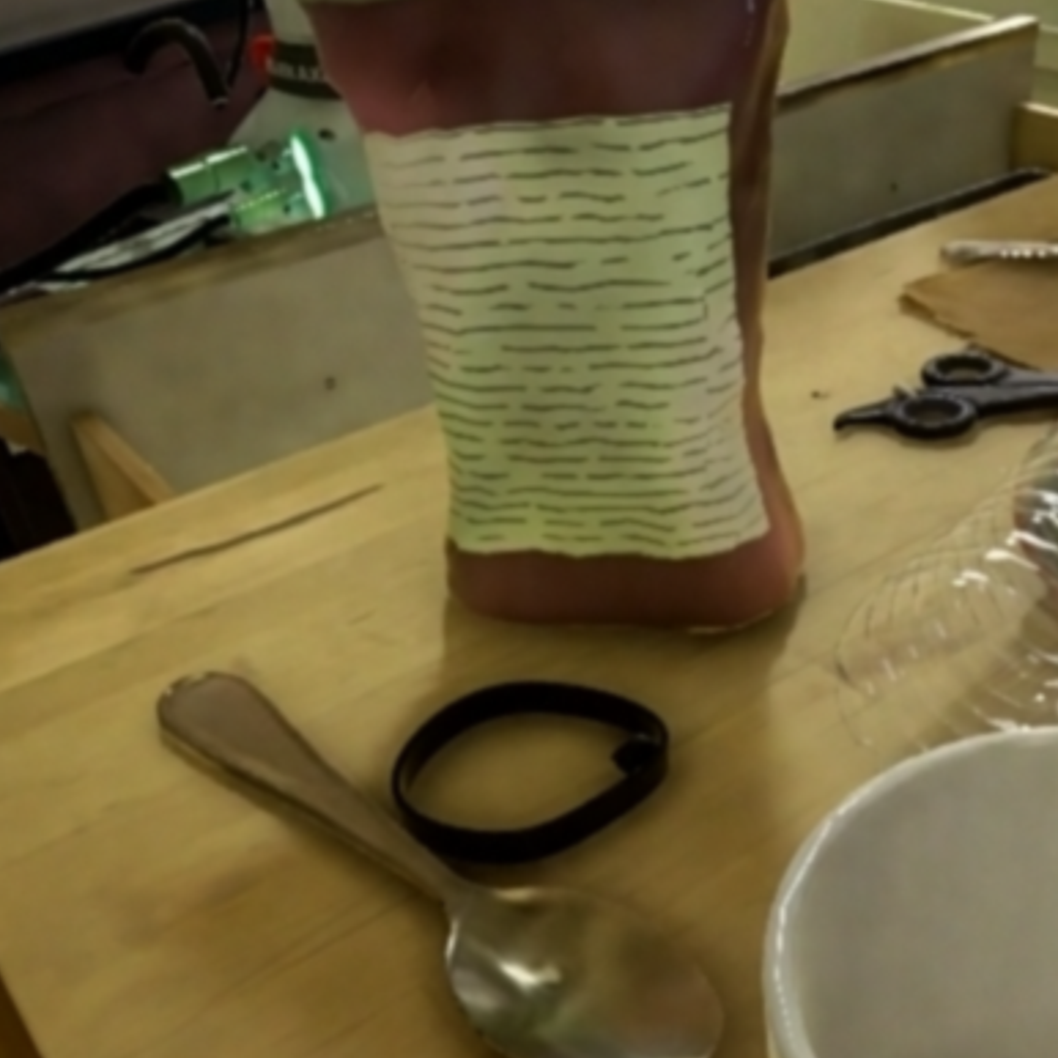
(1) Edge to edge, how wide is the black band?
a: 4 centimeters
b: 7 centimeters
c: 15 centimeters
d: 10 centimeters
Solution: b: 7 centimeters
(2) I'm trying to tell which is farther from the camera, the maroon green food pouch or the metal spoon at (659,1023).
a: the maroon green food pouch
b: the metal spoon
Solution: a: the maroon green food pouch
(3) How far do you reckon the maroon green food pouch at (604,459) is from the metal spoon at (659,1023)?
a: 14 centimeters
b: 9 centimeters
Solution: a: 14 centimeters
